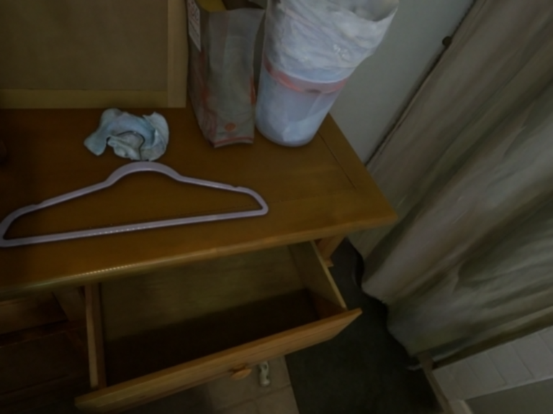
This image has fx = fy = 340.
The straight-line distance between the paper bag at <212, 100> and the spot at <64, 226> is 346 mm.
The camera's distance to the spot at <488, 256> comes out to 1060 mm.
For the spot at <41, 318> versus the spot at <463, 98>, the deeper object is the spot at <463, 98>.
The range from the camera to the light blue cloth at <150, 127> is 701 mm.
